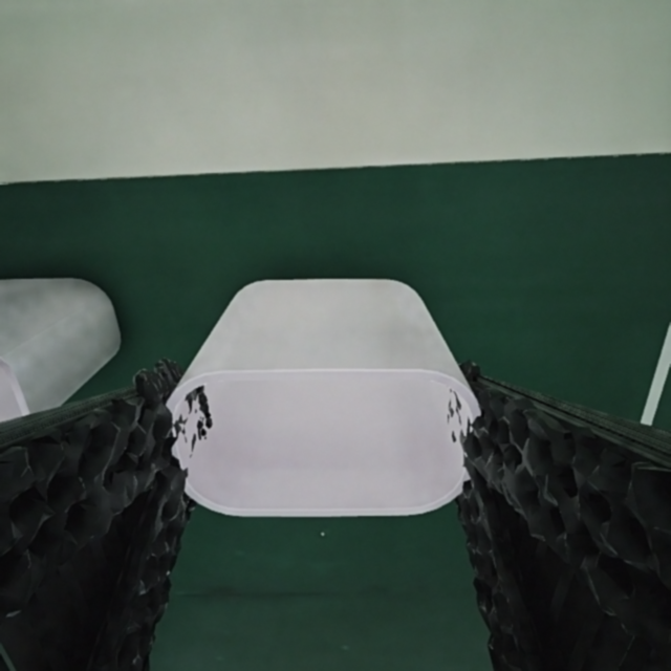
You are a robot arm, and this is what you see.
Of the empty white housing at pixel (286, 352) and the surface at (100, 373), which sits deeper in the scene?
the surface at (100, 373)
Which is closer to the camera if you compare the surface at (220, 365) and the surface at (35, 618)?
the surface at (35, 618)
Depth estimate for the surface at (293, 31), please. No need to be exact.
about 0.10 m
